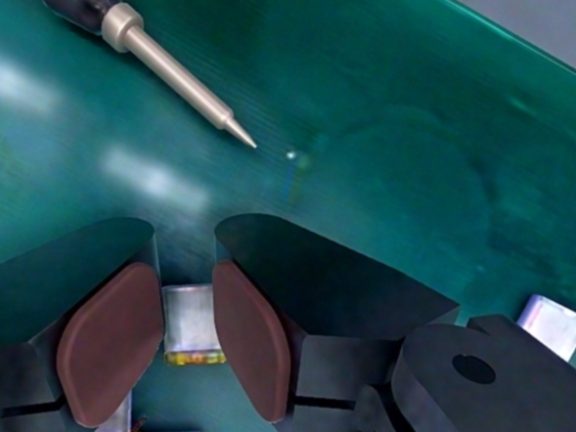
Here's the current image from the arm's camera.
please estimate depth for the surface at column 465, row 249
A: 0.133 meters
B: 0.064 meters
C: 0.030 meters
A
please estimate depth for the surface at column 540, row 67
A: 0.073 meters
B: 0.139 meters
B
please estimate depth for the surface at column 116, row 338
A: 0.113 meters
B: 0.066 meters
B
